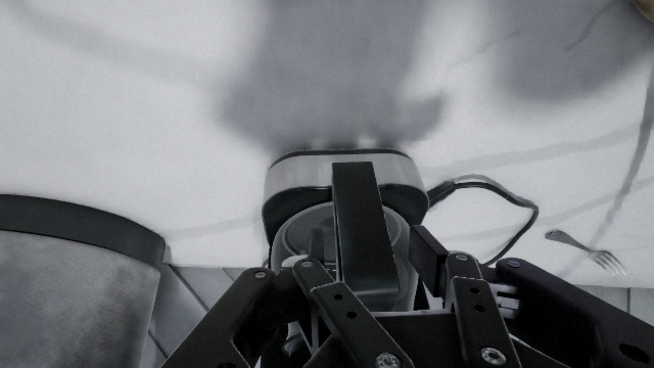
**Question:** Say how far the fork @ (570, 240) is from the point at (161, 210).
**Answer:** 0.514 m

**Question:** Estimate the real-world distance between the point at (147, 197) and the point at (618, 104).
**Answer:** 0.418 m

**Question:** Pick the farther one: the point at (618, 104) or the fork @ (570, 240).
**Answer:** The fork @ (570, 240)

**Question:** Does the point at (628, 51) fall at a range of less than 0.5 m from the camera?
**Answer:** Yes

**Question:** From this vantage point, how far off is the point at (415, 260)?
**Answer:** 0.158 m

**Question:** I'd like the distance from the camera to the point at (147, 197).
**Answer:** 0.289 m

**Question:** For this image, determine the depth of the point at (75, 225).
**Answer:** 0.274 m

